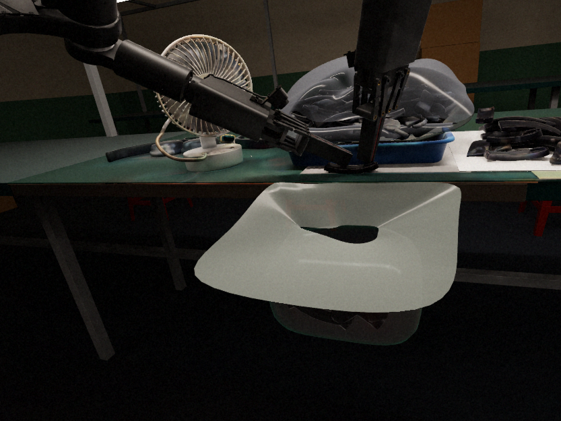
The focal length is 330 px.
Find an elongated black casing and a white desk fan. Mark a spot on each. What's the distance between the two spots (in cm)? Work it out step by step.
Elongated black casing: at (341, 170), depth ≈ 49.3 cm
White desk fan: at (219, 159), depth ≈ 60.3 cm
Offset in the image plane ≈ 21.8 cm
Depth offset = 60.3 - 49.3 = 11.0 cm
Straight-line distance = √(offset in the image plane² + depth offset²) = √(21.8² + 11.0²) = 24.4 cm
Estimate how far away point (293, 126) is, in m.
0.458
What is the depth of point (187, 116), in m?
0.574
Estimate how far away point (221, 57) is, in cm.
58.0
